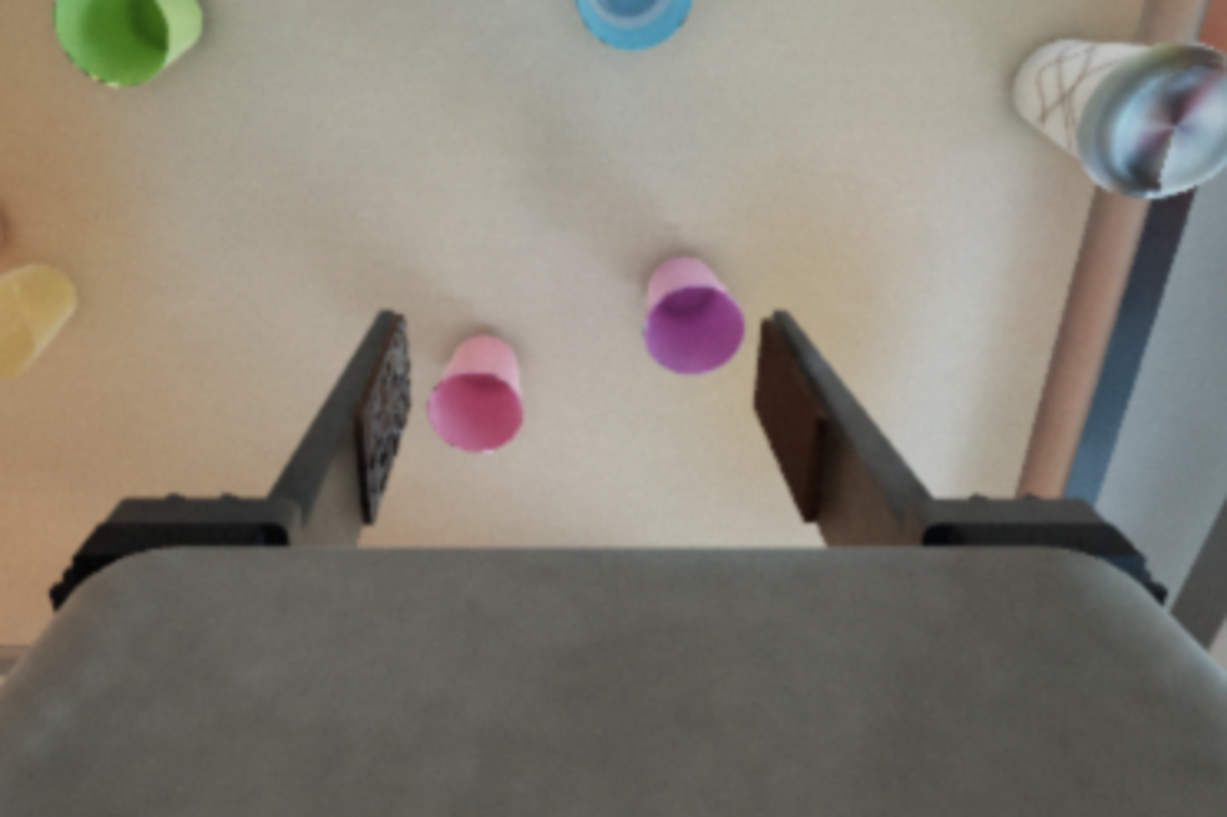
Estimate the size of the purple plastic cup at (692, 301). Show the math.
True span ≈ 9.0 cm
Opposite edges: (692, 258), (692, 373)
Apparent span = 373 - 258 = 115 px
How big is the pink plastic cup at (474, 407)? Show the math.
True span ≈ 9.4 cm
Opposite edges: (474, 337), (474, 453)
Apparent span = 453 - 337 = 116 px
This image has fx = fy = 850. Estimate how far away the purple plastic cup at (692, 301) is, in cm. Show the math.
Distance from the camera = focal length * true span / apparent span = 850 * 9.0 / 115 = 66.5 cm
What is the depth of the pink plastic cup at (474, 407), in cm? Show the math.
Distance from the camera = focal length * true span / apparent span = 850 * 9.4 / 116 = 68.9 cm
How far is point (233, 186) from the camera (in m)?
0.679
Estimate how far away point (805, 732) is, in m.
0.083
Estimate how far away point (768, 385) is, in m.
0.195
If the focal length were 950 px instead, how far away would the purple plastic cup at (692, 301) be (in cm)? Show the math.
Distance from the camera = focal length * true span / apparent span = 950 * 9.0 / 115 = 74.3 cm
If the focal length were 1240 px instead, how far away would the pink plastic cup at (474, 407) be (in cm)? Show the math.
Distance from the camera = focal length * true span / apparent span = 1240 * 9.4 / 116 = 100.5 cm
